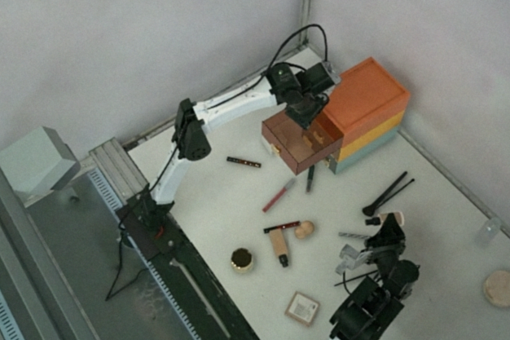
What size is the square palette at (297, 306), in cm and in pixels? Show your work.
Physical span ≈ 7.0 cm
Opposite edges: (289, 302), (314, 315)
Span in pixels = √((314 − 289)² + (315 − 302)²) = 28 px
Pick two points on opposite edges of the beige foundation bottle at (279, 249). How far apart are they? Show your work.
Physical span ≈ 8.9 cm
Opposite edges: (273, 230), (284, 261)
Span in pixels = √((284 − 273)² + (261 − 230)²) = 33 px
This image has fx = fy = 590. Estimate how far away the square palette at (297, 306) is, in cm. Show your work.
Distance = focal length × physical span ÷ span in pixels = 590 × 7.0 ÷ 28 = 147.5 cm
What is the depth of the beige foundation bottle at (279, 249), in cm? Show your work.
Distance = focal length × physical span ÷ span in pixels = 590 × 8.9 ÷ 33 = 159.1 cm
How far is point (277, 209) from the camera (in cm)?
168.0
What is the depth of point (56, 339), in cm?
53.1
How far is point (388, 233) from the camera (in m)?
1.485
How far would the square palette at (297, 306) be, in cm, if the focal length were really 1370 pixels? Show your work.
Distance = focal length × physical span ÷ span in pixels = 1370 × 7.0 ÷ 28 = 342.5 cm
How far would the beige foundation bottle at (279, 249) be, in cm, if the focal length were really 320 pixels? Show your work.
Distance = focal length × physical span ÷ span in pixels = 320 × 8.9 ÷ 33 = 86.3 cm
